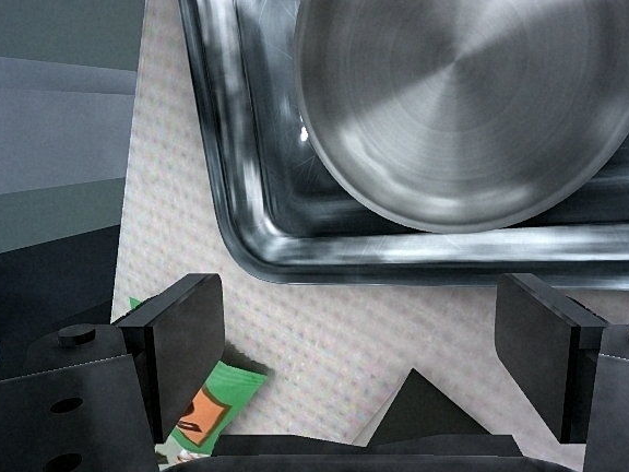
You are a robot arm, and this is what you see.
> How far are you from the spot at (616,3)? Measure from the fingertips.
About 14.2 centimeters.
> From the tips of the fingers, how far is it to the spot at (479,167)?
About 10.7 centimeters.
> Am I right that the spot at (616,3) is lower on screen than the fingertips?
No.
